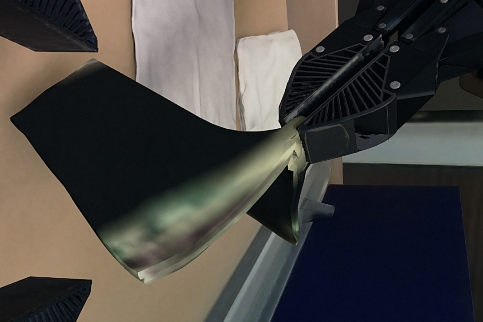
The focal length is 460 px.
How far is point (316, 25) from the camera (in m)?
1.209
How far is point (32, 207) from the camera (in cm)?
39.7
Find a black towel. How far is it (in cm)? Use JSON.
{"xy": [166, 171], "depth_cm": 22.0}
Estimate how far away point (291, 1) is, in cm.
120.5
